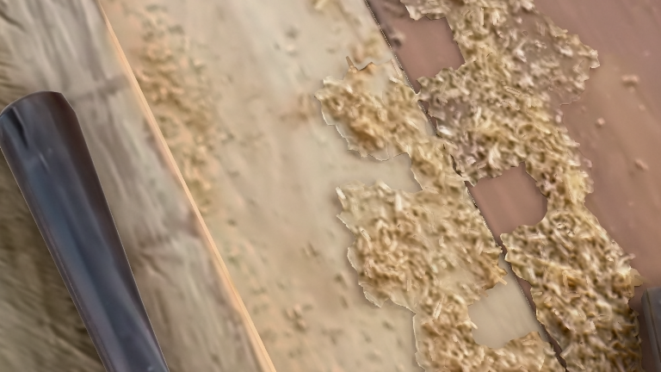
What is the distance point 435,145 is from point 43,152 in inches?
7.78

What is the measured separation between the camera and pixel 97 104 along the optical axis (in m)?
1.09

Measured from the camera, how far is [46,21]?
1110 mm

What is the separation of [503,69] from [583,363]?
0.15 metres

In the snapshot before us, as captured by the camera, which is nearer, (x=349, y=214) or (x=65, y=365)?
(x=65, y=365)

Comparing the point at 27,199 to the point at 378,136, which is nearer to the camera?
the point at 27,199

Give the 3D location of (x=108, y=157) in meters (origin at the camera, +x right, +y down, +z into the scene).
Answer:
(-0.101, -0.013, 1.086)

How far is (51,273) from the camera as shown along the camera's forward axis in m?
1.07

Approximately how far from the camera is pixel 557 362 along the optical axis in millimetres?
1104

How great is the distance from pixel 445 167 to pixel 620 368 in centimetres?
12.9

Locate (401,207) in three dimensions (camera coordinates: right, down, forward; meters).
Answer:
(0.034, 0.010, 1.135)

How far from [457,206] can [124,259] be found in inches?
6.88

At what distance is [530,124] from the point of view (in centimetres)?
114.7

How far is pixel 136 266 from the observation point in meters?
1.07

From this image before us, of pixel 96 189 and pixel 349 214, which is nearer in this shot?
pixel 96 189

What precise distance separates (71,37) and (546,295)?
0.25 meters

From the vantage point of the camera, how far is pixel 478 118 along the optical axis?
1149 mm

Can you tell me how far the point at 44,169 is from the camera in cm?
105.7

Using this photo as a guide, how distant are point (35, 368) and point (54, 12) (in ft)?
0.56

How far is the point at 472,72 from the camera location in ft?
3.80

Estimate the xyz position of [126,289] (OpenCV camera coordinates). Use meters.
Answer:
(-0.089, 0.045, 1.039)
